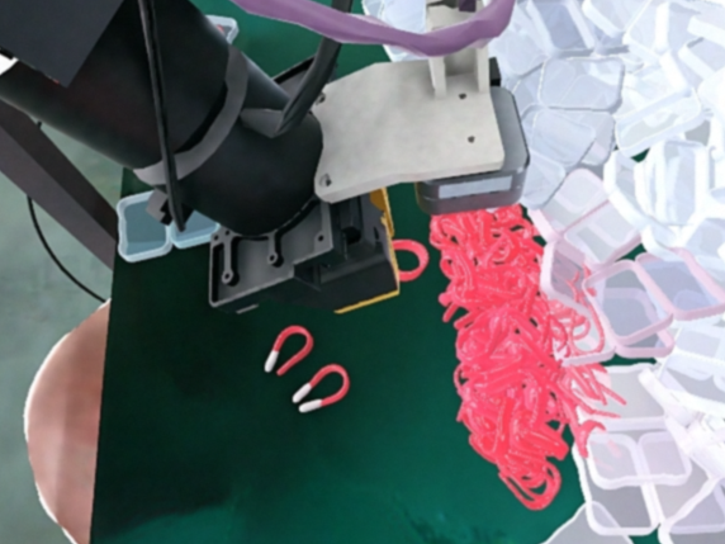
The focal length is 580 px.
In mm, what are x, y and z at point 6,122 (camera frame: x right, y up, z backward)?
(-344, 145, -581)

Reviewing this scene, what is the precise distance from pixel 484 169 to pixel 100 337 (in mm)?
621

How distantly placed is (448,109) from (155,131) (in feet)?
0.33

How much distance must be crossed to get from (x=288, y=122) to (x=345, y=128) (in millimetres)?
48

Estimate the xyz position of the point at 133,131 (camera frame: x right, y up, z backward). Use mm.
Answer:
(-66, 41, -173)

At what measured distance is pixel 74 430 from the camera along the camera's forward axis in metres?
0.69

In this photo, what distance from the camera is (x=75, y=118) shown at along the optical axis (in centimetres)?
16.6

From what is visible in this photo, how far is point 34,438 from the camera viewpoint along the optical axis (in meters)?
0.65

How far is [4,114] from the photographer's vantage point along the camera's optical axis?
1.900ft

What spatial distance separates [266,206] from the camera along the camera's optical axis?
8.48 inches

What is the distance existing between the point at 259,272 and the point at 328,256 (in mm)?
33

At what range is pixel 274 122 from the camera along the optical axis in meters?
0.18

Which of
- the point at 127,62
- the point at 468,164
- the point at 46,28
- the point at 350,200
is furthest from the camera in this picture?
the point at 350,200

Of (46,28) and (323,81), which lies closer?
(46,28)

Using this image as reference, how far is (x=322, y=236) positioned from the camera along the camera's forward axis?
0.21 meters

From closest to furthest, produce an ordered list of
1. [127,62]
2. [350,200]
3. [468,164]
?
[127,62], [468,164], [350,200]

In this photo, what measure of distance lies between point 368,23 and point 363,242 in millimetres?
130

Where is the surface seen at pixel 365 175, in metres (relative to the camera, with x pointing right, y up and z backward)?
(0.001, 0.034, -0.207)

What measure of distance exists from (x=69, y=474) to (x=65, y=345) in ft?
0.46

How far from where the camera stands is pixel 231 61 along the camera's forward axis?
202 mm

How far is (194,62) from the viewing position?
0.568ft

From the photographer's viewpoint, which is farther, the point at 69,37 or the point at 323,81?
the point at 323,81
